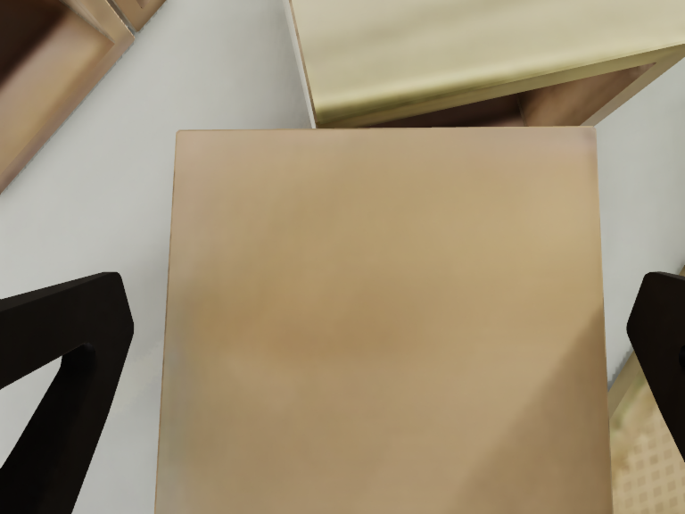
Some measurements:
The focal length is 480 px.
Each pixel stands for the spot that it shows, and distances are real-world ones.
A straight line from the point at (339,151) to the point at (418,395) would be 5.1 centimetres long.
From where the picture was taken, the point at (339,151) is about 9.9 centimetres away.
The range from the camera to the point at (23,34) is 18.7 centimetres.
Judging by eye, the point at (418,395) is 9.3 centimetres from the camera.
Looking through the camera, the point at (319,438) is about 9.2 centimetres away.
